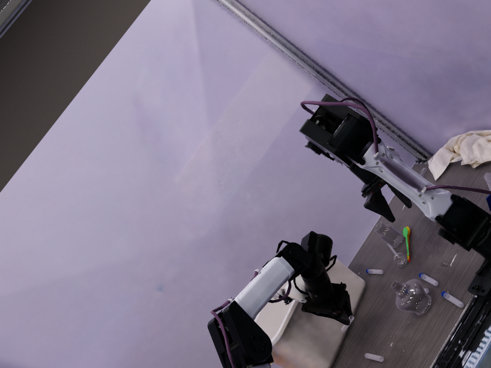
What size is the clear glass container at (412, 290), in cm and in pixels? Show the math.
Real span ≈ 7.7 cm
Edge pixels: (395, 299), (429, 295)
Span in the image = √((429 − 395)² + (299 − 295)²) = 34 px
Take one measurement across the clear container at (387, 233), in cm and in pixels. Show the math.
Real span ≈ 8.3 cm
Edge pixels: (376, 225), (401, 243)
Span in the image = √((401 − 376)² + (243 − 225)²) = 31 px
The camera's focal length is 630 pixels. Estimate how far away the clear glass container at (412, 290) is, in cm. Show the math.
Depth = focal length × real span / span in the image = 630 × 7.7 / 34 = 142.7 cm
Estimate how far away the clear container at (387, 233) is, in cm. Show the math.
Depth = focal length × real span / span in the image = 630 × 8.3 / 31 = 168.7 cm
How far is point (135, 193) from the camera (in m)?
1.792
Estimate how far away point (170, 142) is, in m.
1.824
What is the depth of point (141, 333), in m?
1.789
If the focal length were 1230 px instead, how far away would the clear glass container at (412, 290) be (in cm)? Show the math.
Depth = focal length × real span / span in the image = 1230 × 7.7 / 34 = 278.6 cm
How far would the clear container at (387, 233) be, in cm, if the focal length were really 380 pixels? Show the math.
Depth = focal length × real span / span in the image = 380 × 8.3 / 31 = 101.7 cm
